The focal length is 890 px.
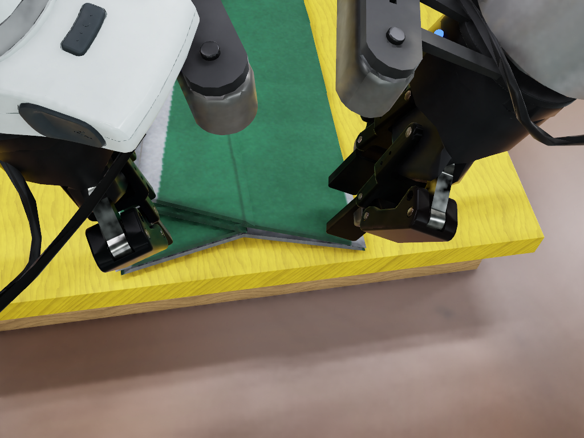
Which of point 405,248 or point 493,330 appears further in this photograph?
point 493,330

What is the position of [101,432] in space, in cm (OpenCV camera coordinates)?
(-12.1, 13.6, 56.5)

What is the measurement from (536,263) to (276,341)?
21.5 cm

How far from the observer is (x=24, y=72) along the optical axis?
31.4 cm

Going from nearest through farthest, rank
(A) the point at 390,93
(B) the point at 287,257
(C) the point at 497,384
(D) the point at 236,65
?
(D) the point at 236,65 < (A) the point at 390,93 < (B) the point at 287,257 < (C) the point at 497,384

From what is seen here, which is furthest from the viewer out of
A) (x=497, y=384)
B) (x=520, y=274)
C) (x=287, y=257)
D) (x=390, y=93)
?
(x=520, y=274)

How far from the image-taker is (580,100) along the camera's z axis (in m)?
0.786

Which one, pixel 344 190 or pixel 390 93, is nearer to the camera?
pixel 390 93

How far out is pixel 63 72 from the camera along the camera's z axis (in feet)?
1.035

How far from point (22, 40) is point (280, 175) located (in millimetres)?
292

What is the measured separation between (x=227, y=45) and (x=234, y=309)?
0.990 feet

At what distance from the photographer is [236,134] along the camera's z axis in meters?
0.602

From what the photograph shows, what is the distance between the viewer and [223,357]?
1.984ft

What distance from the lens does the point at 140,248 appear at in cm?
42.1

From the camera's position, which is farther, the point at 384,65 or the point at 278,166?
the point at 278,166

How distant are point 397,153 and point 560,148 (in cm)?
32.2

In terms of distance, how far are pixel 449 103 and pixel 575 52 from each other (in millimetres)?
72

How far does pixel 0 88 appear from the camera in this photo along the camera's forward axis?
1.025 ft

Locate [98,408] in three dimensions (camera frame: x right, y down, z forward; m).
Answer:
(-0.125, 0.123, 0.573)

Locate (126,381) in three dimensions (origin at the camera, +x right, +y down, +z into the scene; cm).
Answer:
(-11.0, 10.8, 58.6)

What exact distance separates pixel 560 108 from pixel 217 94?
176 mm

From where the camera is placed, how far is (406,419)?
597 mm

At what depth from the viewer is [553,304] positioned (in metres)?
0.663
